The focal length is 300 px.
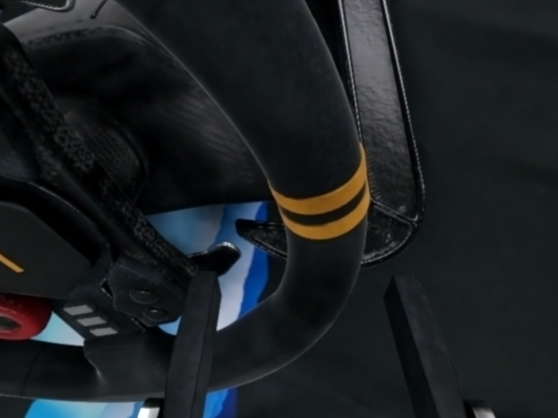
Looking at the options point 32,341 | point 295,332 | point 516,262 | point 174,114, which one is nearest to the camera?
point 295,332

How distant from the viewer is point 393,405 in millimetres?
220

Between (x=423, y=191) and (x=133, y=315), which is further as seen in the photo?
(x=423, y=191)

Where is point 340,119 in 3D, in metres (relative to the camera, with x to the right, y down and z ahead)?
(0.014, -0.020, 0.067)

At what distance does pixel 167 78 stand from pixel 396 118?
0.536 ft

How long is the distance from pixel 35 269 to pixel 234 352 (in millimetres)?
96

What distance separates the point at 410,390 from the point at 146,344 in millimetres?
134

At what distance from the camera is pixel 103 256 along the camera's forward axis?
0.416ft

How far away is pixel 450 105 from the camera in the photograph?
0.25m

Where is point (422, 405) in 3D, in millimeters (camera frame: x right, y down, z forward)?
(41, 57, 87)

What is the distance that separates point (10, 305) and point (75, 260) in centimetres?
5.1

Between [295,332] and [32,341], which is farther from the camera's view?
[32,341]

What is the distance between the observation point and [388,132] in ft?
0.73

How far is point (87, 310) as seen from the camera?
149mm

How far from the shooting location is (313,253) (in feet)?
0.30

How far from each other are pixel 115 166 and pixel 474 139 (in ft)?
0.83

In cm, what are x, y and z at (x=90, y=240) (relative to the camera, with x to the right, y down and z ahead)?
(-7.5, 1.2, 12.0)

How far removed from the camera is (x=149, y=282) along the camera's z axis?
0.13m

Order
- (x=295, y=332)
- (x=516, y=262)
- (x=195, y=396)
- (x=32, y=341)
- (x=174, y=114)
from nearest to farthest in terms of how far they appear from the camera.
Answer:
1. (x=195, y=396)
2. (x=295, y=332)
3. (x=174, y=114)
4. (x=32, y=341)
5. (x=516, y=262)

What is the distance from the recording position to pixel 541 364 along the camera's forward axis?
0.21 meters

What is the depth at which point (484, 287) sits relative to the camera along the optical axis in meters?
0.23

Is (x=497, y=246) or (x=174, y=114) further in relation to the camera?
(x=497, y=246)

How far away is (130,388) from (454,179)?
0.881 ft
